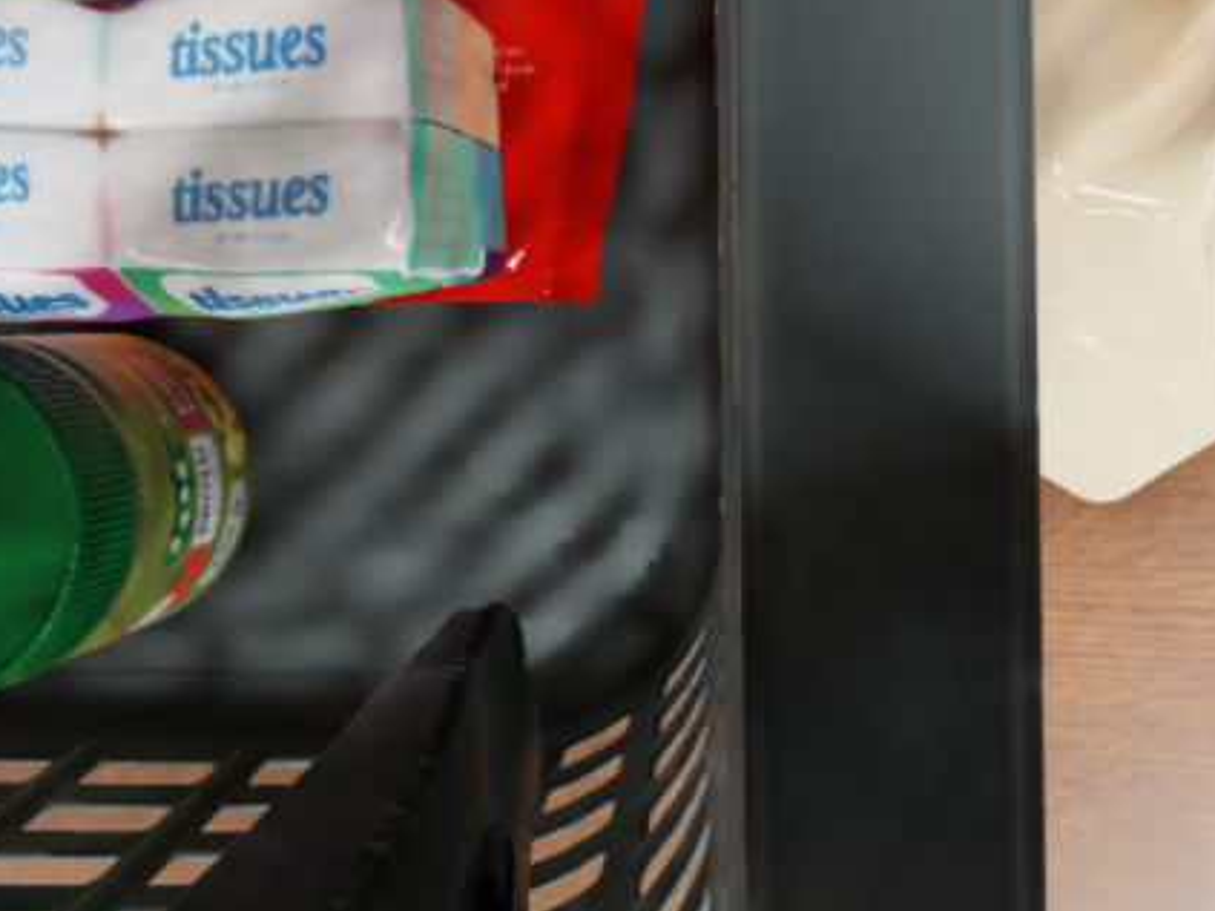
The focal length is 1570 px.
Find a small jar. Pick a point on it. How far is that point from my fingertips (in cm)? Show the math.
Where the fingertips would meet: at (889, 698), depth ≈ 9.7 cm
Small jar: at (193, 544), depth ≈ 32.7 cm
Forward = object depth - fingertip depth = 32.7 - 9.7 = 23.0 cm
Right of the fingertips ≈ -12.7 cm
Down from the fingertips ≈ 2.8 cm
Total distance = √(forward² + right² + down²) = √(23.0² + (-12.7)² + 2.8²) = 26.4 cm
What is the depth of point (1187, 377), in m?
0.338
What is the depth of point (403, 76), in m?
0.261
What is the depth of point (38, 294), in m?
0.274
